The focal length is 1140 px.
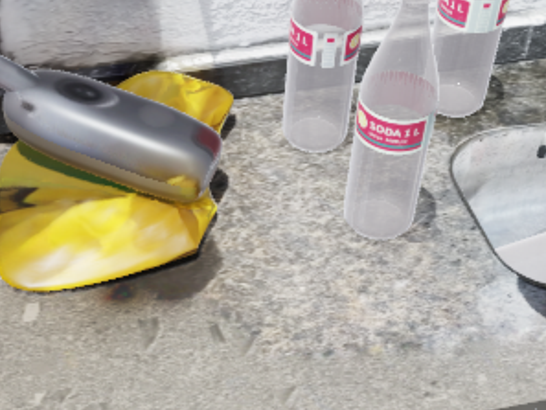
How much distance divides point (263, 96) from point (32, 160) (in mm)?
320

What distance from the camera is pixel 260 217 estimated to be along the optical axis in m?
1.335

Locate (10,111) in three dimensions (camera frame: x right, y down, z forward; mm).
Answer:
(-304, -108, 1306)

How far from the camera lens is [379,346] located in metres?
1.211

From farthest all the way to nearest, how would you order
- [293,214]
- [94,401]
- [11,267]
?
1. [293,214]
2. [11,267]
3. [94,401]

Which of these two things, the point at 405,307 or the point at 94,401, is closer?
the point at 94,401

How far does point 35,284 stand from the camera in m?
1.228

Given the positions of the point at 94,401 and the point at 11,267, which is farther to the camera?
the point at 11,267

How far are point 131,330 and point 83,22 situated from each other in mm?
392

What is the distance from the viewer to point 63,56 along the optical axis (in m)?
1.388

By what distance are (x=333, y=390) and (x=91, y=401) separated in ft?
0.807

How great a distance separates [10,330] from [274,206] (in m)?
0.345

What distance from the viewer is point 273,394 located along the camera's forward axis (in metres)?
1.159

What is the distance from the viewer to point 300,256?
4.251 feet

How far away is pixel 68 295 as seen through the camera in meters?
1.234

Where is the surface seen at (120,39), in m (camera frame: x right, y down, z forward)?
(-0.187, -0.203, 1.395)

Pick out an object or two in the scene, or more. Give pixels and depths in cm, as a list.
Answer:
- soda bottle [460,70]: 142.4 cm

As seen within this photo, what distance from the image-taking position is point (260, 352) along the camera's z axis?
1.196 meters
